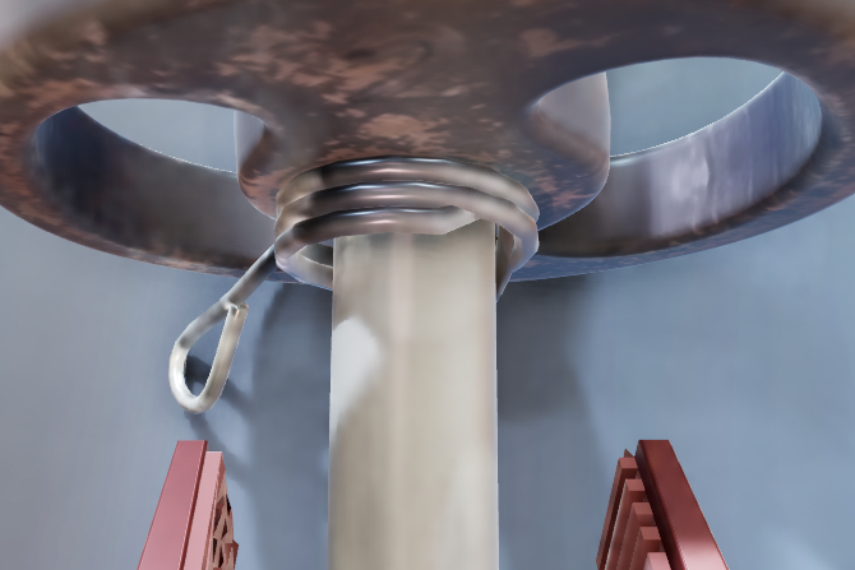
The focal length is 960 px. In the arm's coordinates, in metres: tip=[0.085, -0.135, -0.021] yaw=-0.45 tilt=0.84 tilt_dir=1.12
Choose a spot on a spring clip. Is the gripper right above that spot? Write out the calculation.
Spring clip: at (446, 195)
Going straight down, the gripper lands at: (417, 506)
Offset right in the image ≈ 0.003 m
Offset up in the image ≈ 0.044 m
Image right, in the arm's axes = (cos(yaw), sin(yaw)) = (cos(-0.45), sin(-0.45)) = (0.900, -0.435)
Image up, in the arm's axes = (-sin(yaw), cos(yaw)) = (0.435, 0.900)
Move = offset right × image right + offset up × image up = 0.003 × (0.900, -0.435) + 0.044 × (0.435, 0.900) = (0.022, 0.038) m
Goal = tip + move = (0.085, -0.135) + (0.022, 0.038) = (0.107, -0.097) m
Distance to move = √(0.022² + 0.038²) = 0.044 m
Lined up (within 0.02 m)? 0.044 ≥ 0.02, so no
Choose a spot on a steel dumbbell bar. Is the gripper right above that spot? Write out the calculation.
Steel dumbbell bar: at (428, 404)
Going straight down, the gripper lands at: (417, 506)
Offset right in the image ≈ 0.002 m
Offset up in the image ≈ 0.015 m
Image right, in the arm's axes = (cos(yaw), sin(yaw)) = (cos(-0.45), sin(-0.45)) = (0.900, -0.435)
Image up, in the arm's axes = (-sin(yaw), cos(yaw)) = (0.435, 0.900)
Move = offset right × image right + offset up × image up = 0.002 × (0.900, -0.435) + 0.015 × (0.435, 0.900) = (0.008, 0.013) m
Goal = tip + move = (0.085, -0.135) + (0.008, 0.013) = (0.093, -0.122) m
Distance to move = √(0.008² + 0.013²) = 0.015 m
Lined up (within 0.02 m)? 0.015 < 0.02, so yes
